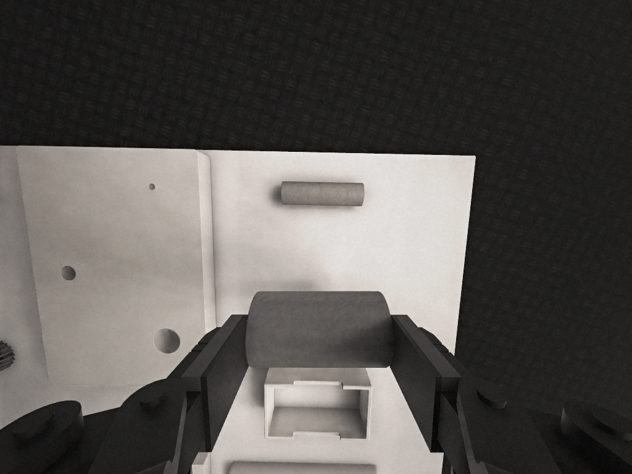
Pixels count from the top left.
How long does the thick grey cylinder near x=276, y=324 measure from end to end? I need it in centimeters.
5.8 cm.
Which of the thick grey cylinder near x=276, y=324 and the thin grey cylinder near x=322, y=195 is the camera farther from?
The thin grey cylinder.
